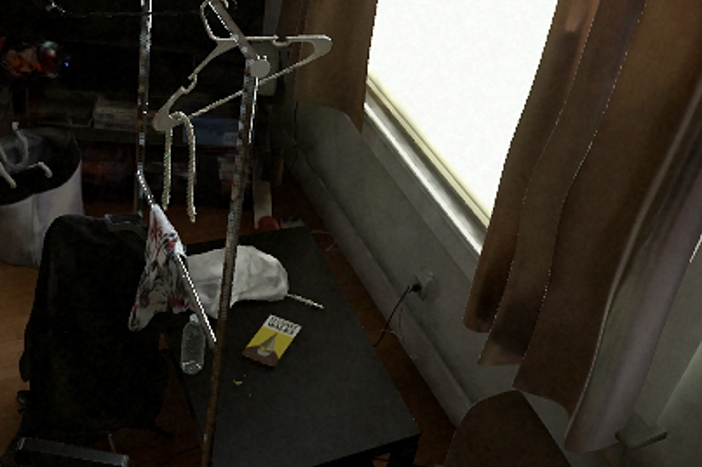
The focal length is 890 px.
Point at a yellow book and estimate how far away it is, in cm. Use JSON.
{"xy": [272, 337], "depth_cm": 261.7}
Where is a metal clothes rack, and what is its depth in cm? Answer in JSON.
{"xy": [263, 67], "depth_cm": 154.5}
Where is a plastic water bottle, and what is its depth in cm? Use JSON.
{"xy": [192, 366], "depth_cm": 244.4}
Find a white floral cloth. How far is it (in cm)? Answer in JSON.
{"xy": [162, 274], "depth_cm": 226.0}
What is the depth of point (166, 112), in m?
1.80
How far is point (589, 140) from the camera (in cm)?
197.8
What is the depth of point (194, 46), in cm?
344.4
